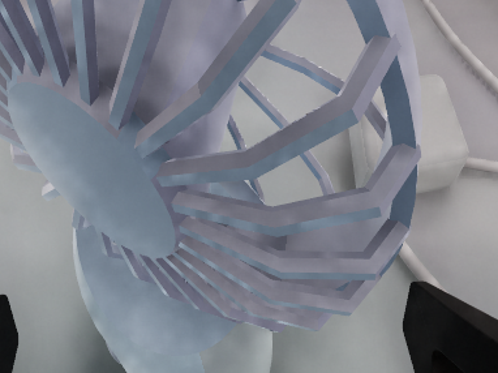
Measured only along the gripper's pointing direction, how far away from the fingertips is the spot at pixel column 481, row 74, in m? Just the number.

0.120

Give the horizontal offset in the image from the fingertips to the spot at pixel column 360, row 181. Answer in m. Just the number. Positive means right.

0.050

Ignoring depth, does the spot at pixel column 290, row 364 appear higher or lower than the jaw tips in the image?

lower

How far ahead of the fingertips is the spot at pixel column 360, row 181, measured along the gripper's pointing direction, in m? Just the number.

0.060

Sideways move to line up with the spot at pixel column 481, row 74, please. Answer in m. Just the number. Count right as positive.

0.115

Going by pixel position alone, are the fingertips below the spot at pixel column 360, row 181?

yes

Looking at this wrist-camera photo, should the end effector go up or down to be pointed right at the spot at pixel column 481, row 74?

up

